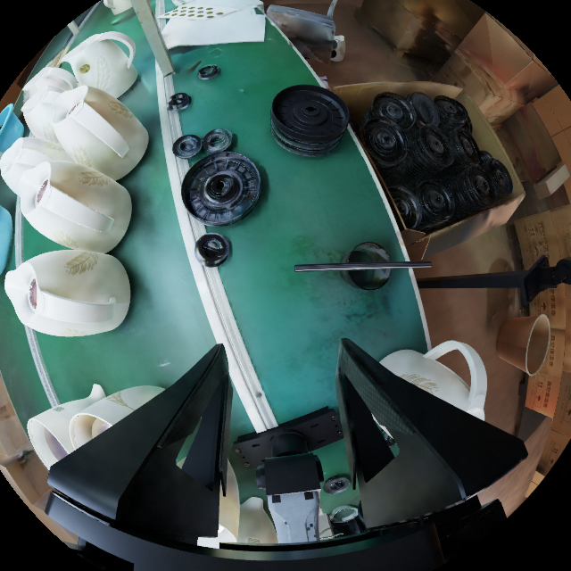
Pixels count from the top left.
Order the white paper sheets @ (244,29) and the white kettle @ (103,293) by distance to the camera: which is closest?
The nearer one is the white kettle.

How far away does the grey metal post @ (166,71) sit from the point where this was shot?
Maybe 356 millimeters.

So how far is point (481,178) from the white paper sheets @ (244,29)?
It's about 830 millimeters.

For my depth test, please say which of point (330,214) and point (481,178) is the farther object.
Point (481,178) is the farther one.

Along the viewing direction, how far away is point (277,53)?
I'd say 391 millimeters.

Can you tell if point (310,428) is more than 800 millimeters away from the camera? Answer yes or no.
no

